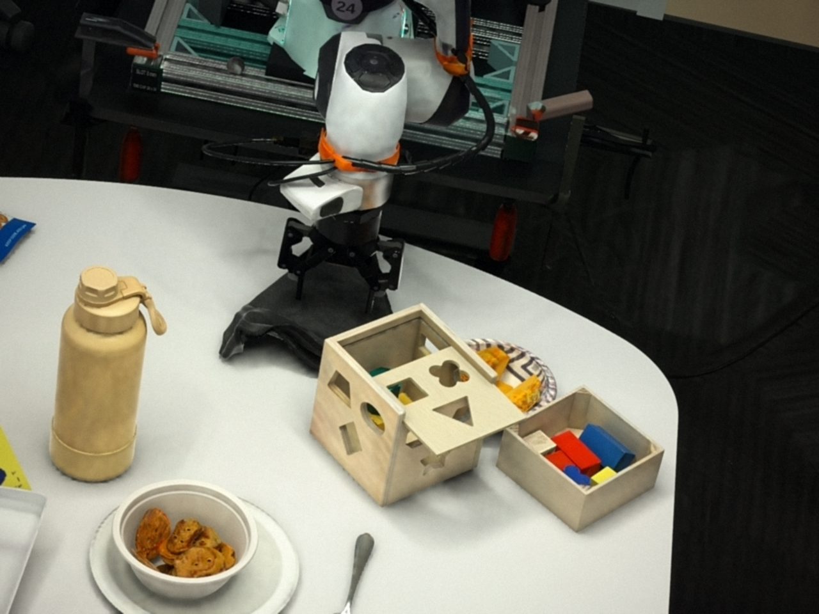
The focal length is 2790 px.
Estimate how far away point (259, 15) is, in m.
3.612
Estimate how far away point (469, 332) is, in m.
3.345
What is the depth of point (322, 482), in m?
3.109
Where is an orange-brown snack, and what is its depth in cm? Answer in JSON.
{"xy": [149, 552], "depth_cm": 295.6}
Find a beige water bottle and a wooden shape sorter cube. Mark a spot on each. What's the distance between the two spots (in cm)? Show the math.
Beige water bottle: pixel (91, 427), depth ≈ 300.1 cm
Wooden shape sorter cube: pixel (343, 421), depth ≈ 310.0 cm
Gap across the image ≈ 26.8 cm
Depth gap = 310.0 − 300.1 = 9.9 cm
Distance = √(gap across the image² + depth gap²) = √(26.8² + 9.9²) = 28.6 cm
